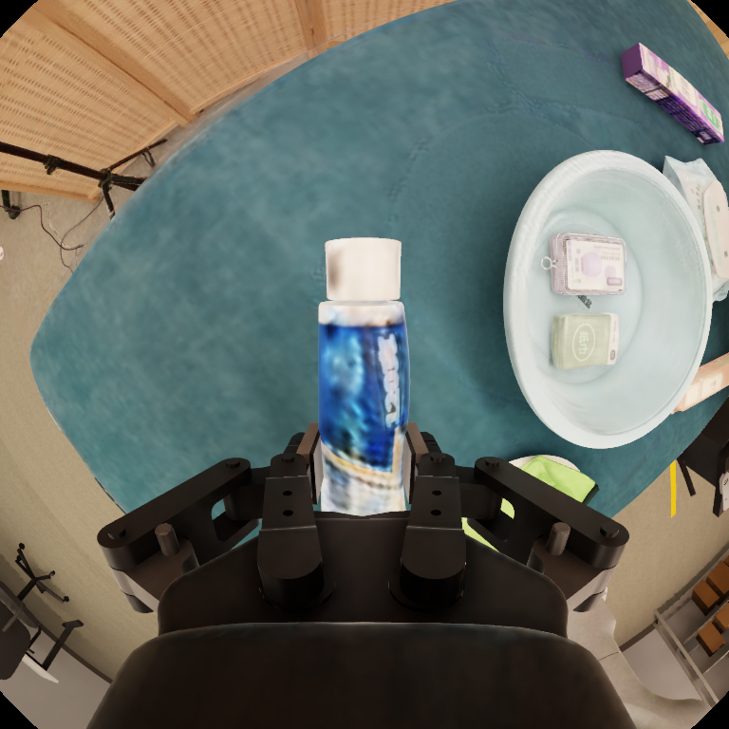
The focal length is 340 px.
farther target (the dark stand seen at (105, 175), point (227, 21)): the dark stand seen at (105, 175)
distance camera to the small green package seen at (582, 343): 0.282 m
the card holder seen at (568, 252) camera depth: 0.257 m
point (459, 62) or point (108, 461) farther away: point (108, 461)
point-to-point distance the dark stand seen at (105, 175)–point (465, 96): 0.952 m
